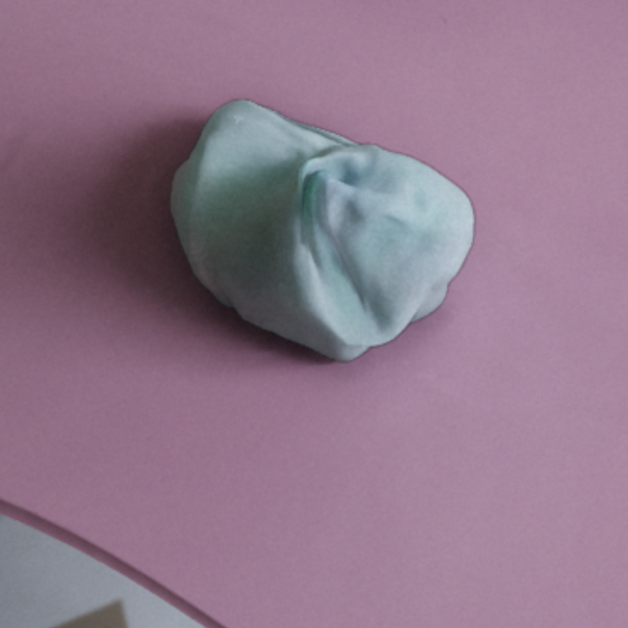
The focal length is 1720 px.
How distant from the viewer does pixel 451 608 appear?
590 millimetres

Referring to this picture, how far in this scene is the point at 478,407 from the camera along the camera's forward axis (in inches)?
25.01

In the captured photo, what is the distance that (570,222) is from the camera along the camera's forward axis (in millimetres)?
678

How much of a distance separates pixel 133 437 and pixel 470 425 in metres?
0.13

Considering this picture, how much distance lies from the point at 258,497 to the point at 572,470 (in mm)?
114

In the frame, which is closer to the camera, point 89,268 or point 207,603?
point 207,603

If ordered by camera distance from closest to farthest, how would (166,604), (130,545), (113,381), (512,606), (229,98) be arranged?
(512,606) < (130,545) < (113,381) < (229,98) < (166,604)

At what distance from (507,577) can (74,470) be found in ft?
0.55

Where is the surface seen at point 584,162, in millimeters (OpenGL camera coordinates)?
(110, 61, -694)

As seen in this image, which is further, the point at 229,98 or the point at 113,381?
the point at 229,98

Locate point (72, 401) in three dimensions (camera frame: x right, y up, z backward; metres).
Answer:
(-0.092, -0.034, -0.665)

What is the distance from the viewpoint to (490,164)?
701 mm

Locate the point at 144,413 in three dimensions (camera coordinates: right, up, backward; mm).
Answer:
(-64, -38, -657)

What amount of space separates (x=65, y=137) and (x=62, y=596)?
0.28 meters

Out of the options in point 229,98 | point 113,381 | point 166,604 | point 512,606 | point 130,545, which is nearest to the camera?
point 512,606

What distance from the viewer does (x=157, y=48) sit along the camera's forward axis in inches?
30.30

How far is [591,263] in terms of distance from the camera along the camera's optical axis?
665mm

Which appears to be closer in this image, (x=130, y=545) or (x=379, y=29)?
(x=130, y=545)

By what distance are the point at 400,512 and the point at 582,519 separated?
65 mm

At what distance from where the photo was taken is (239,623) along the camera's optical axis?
600 millimetres

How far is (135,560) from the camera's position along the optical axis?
62.1cm

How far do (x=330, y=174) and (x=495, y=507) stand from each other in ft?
0.43

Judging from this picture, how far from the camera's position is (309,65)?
0.75 metres
